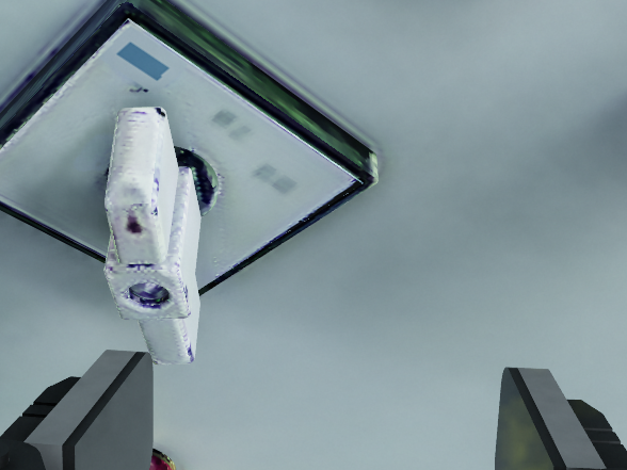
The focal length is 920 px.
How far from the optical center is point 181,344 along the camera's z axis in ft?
0.503

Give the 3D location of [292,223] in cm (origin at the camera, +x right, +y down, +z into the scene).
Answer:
(-0.4, -0.2, 16.4)

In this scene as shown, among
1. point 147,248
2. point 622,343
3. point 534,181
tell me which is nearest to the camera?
point 147,248

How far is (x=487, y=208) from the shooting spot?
0.171 m

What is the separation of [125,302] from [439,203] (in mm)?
61

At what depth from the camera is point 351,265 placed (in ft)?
0.604

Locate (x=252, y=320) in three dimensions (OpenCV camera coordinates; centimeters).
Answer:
(-1.3, 1.8, 19.8)

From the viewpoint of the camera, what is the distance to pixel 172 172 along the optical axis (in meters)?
0.143

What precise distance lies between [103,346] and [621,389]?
121 millimetres

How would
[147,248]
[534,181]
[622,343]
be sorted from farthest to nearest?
[622,343] → [534,181] → [147,248]

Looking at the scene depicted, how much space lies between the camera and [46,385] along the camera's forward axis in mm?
218

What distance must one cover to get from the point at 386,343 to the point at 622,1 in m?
0.096

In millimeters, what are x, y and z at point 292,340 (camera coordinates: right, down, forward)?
(-5, 23, 204)

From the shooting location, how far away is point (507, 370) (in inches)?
5.83

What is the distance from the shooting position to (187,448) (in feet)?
0.795

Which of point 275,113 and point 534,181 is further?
point 534,181

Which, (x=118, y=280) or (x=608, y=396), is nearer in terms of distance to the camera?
(x=118, y=280)

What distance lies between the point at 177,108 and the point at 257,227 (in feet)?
0.100

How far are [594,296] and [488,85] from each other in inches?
2.54

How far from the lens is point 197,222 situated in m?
0.154

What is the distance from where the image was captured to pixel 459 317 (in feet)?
0.648

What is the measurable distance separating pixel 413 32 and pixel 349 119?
0.020 metres

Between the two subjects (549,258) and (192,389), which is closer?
(549,258)
